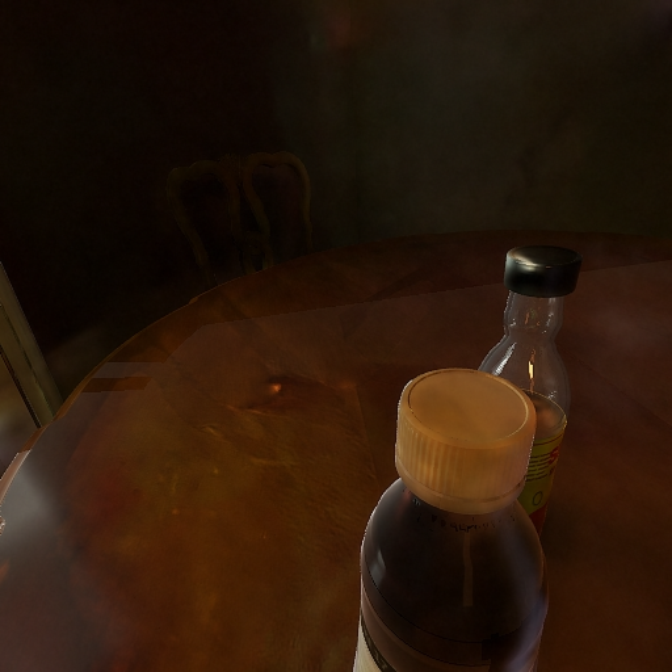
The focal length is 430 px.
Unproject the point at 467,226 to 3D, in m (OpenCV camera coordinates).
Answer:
(0.531, -0.441, 1.740)

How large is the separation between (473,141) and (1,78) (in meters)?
1.398

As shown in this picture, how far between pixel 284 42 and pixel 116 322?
1.058 m

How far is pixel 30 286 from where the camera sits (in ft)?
3.262

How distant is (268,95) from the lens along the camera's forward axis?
4.686 ft

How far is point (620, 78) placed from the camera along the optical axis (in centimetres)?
128.5

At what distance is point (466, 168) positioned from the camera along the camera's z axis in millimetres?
1649

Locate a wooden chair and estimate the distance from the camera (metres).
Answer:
(243, 168), 1.243 metres

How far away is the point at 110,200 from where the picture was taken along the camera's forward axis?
1.095 m

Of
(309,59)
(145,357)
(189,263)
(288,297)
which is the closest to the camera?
(145,357)

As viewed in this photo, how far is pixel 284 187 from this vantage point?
1.586m

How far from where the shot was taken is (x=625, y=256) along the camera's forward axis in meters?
0.785

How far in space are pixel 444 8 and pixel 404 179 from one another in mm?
576

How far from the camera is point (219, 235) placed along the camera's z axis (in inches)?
55.08

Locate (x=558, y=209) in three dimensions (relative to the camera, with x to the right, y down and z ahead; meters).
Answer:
(0.786, -0.447, 1.526)

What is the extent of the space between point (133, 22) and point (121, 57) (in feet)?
0.292

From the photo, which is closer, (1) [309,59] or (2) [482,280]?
(2) [482,280]

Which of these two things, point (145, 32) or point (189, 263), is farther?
point (189, 263)
